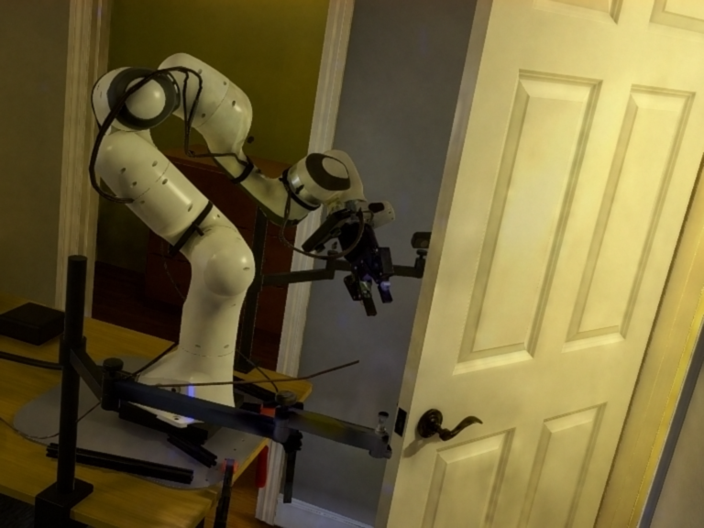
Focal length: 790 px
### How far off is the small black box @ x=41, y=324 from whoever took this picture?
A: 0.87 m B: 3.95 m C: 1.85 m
C: 1.85 m

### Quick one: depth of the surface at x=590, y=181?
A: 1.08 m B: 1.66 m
B: 1.66 m

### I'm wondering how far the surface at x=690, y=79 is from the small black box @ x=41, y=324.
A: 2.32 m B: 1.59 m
B: 1.59 m

